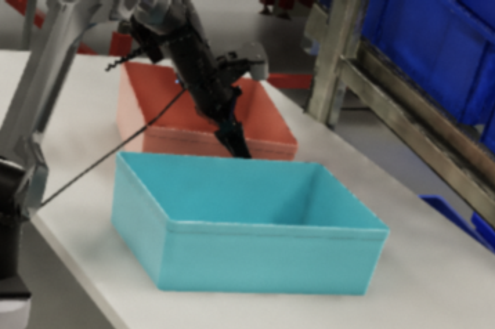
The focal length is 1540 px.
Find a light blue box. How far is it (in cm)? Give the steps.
Location: (165, 199)
Edge pixels: (110, 219), (388, 235)
Size in the image = √((388 − 110)² + (235 − 219)²) = 278 px
True size ≈ 37.8 cm
Distance from the camera = focal length × true size ÷ size in the image = 1540 × 37.8 ÷ 278 = 209.4 cm
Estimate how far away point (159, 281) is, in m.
1.962
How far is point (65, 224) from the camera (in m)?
2.106
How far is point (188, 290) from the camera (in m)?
1.978
